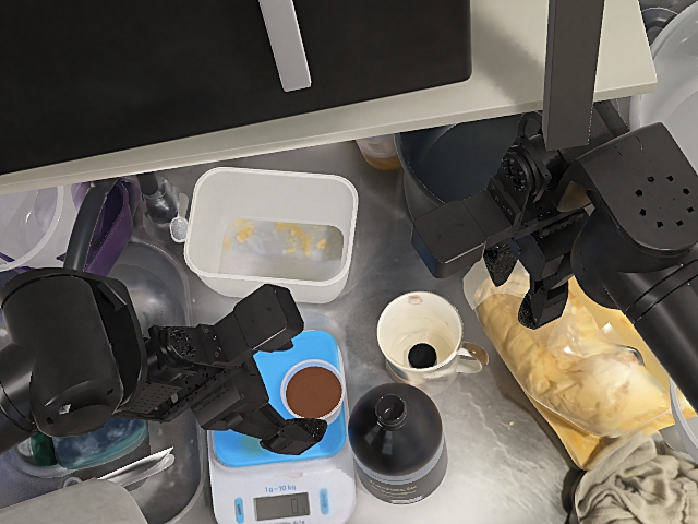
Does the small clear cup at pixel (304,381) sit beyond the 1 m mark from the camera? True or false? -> True
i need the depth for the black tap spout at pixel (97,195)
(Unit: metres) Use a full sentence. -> The range from the camera to the black tap spout at pixel (97,195) is 1.52 m.
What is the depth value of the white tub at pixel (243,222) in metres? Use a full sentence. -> The white tub at pixel (243,222) sits 1.77 m from the camera.
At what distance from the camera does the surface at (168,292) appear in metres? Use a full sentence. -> The camera is separated from the surface at (168,292) by 1.83 m.
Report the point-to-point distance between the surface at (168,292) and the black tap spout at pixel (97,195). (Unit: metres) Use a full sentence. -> The distance from the surface at (168,292) to the black tap spout at pixel (97,195) is 0.33 m.
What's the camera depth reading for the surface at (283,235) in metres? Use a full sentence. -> The surface at (283,235) lies at roughly 1.76 m from the camera.
